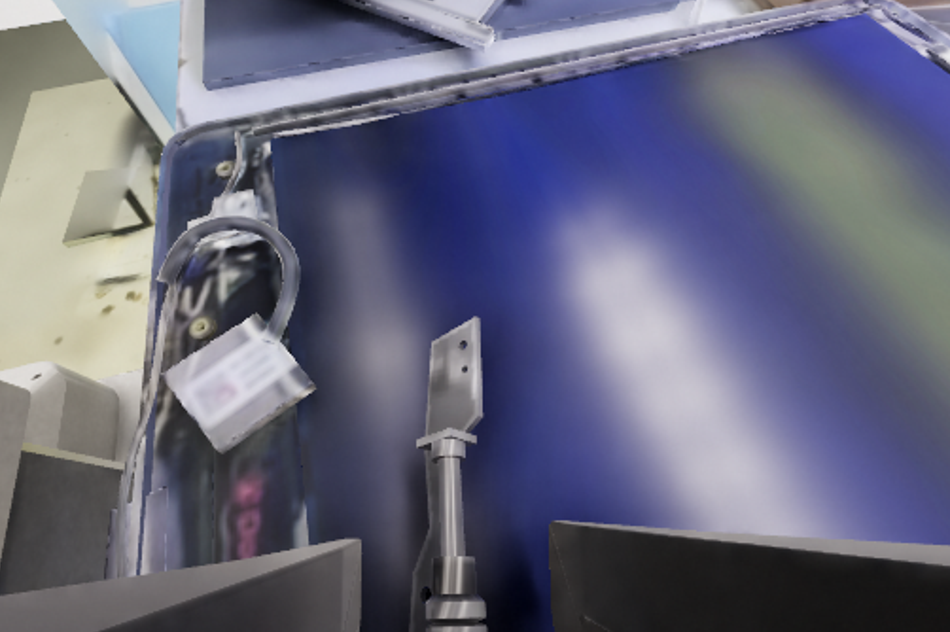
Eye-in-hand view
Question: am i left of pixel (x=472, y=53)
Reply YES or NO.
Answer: YES

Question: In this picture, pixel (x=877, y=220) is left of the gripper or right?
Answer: right

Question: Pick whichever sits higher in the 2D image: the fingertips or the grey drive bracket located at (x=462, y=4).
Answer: the grey drive bracket located at (x=462, y=4)

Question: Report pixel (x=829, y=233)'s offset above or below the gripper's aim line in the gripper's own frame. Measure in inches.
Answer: up by 2.4 in

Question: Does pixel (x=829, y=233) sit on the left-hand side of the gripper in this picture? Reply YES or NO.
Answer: NO

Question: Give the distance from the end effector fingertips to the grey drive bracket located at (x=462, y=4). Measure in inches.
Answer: 7.0 in

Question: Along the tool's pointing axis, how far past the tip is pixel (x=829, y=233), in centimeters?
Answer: 3.2 cm

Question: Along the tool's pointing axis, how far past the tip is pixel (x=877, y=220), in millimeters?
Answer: 33 mm

